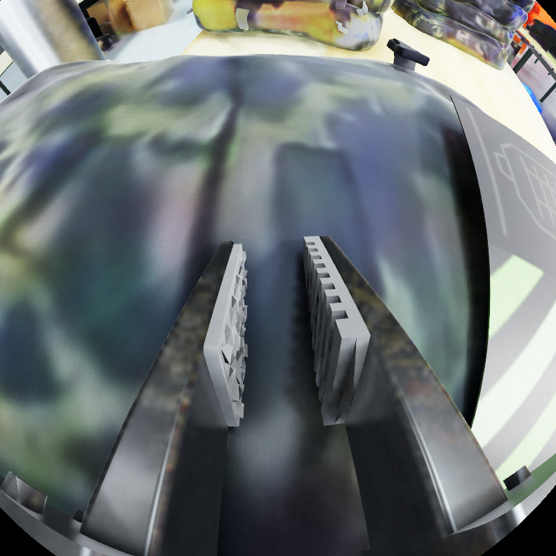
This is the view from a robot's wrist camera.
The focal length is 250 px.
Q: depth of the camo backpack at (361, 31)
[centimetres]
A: 34.2 centimeters
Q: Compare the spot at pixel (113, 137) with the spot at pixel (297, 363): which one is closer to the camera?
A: the spot at pixel (297, 363)
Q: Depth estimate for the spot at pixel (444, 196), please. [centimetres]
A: 8.7 centimeters
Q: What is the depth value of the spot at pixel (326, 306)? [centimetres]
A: 4.1 centimeters
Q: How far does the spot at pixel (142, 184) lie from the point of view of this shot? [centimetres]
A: 7.9 centimeters
